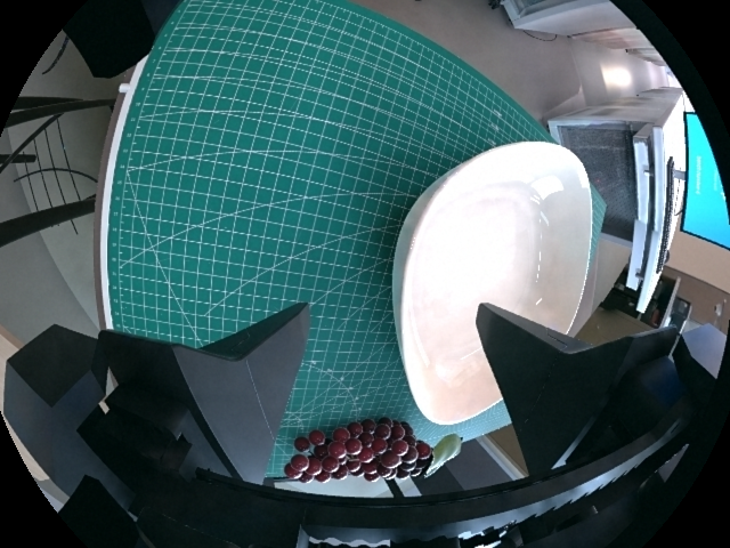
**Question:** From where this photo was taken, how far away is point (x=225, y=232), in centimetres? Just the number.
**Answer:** 14.8

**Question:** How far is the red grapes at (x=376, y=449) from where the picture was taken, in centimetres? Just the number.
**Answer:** 21.6

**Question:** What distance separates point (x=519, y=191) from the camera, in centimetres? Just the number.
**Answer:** 21.6

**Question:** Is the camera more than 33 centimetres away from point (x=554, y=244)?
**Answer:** No

